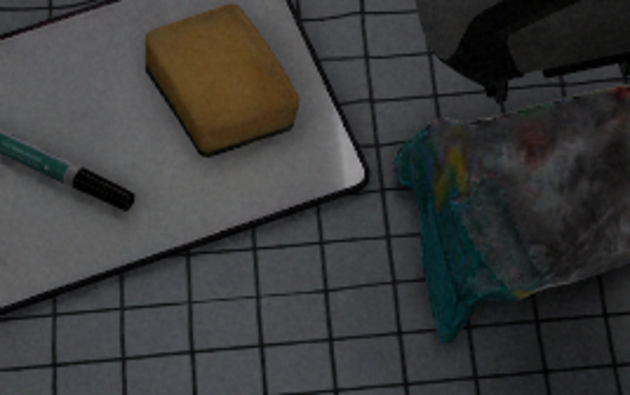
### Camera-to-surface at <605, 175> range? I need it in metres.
1.34 m

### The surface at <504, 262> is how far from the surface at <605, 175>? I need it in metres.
0.10 m

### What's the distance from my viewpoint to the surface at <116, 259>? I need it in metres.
1.35 m

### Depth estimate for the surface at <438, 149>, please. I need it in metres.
1.38 m

